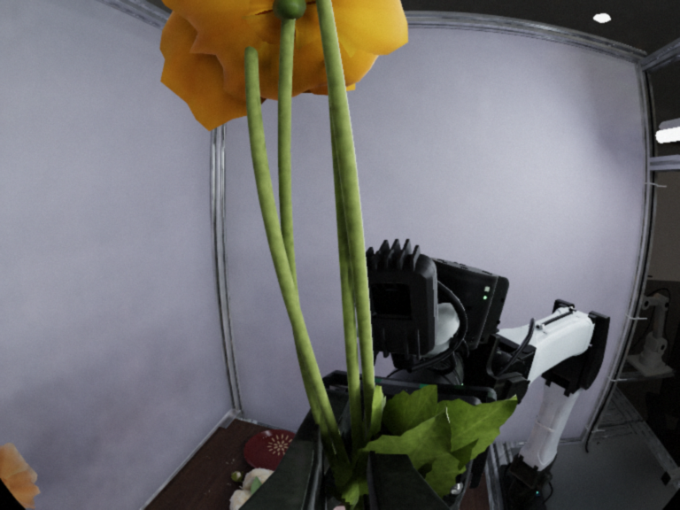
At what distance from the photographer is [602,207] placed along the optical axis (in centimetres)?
53.3

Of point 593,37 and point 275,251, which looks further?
point 593,37

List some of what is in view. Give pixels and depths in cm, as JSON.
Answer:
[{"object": "orange poppy spray", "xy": [229, 60], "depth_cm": 6.1}]

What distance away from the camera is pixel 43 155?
0.981ft

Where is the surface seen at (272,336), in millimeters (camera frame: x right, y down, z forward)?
(-173, 209, 788)

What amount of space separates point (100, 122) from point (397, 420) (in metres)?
0.577

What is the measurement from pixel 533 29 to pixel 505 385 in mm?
693

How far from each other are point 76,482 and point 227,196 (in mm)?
710

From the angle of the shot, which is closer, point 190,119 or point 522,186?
point 522,186

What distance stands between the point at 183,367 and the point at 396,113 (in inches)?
28.78

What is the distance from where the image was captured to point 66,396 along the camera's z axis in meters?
0.341

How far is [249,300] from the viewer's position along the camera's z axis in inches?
30.86

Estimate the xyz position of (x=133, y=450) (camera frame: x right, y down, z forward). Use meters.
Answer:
(-0.415, 0.392, 0.463)

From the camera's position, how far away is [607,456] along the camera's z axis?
0.519 meters

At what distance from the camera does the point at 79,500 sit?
30.4 centimetres

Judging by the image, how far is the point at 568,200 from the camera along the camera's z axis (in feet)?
1.817

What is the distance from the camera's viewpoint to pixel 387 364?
0.724 metres
